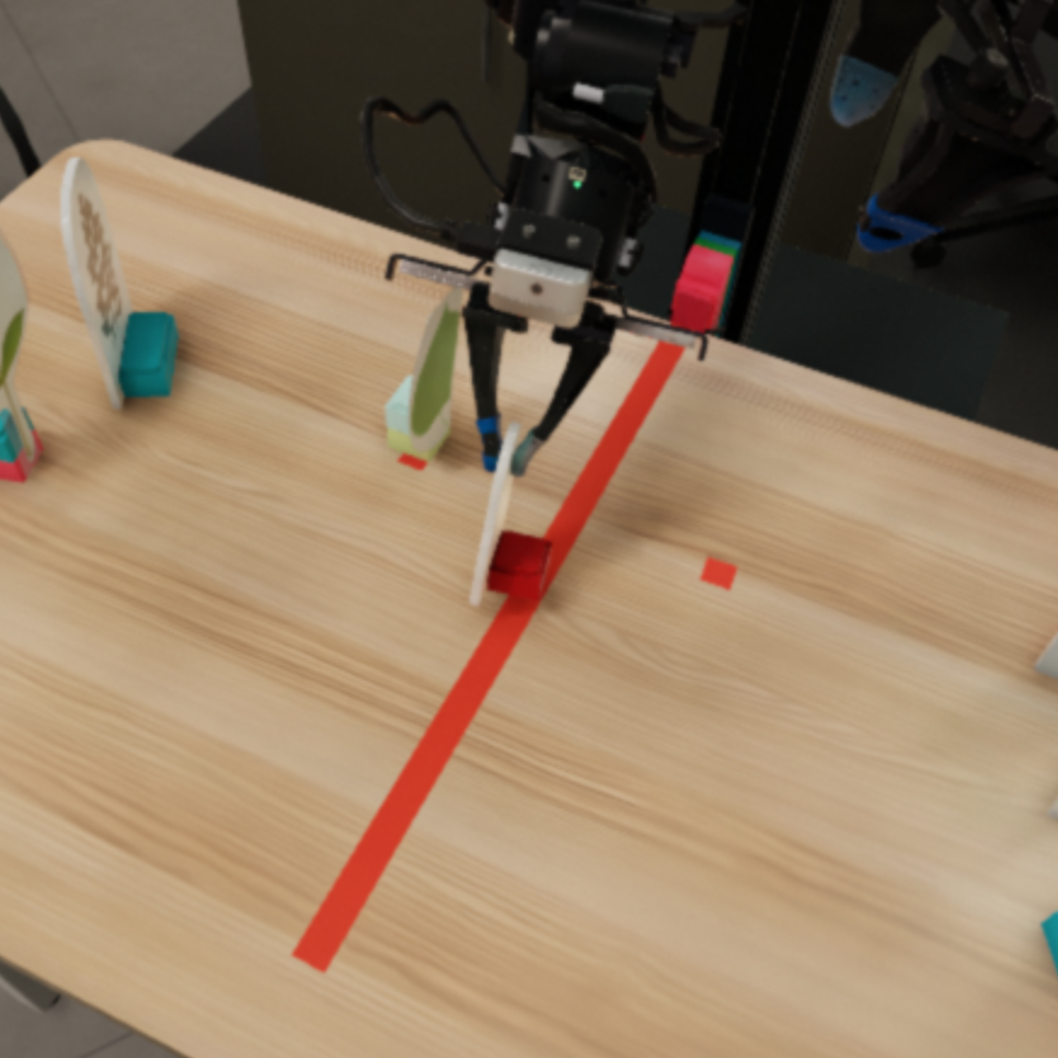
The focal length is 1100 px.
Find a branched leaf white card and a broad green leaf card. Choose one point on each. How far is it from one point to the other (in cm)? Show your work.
Branched leaf white card: at (95, 265), depth ≈ 70.7 cm
Broad green leaf card: at (427, 400), depth ≈ 68.8 cm
Offset in the image plane ≈ 23.2 cm
Depth offset = 70.7 - 68.8 = 1.9 cm
Distance = sqrt(offset in the image plane^2 + depth offset^2) = sqrt(23.2^2 + 1.9^2) = 23.3 cm
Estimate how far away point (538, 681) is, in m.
0.65
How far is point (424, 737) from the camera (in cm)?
63.2
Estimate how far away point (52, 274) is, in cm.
84.1
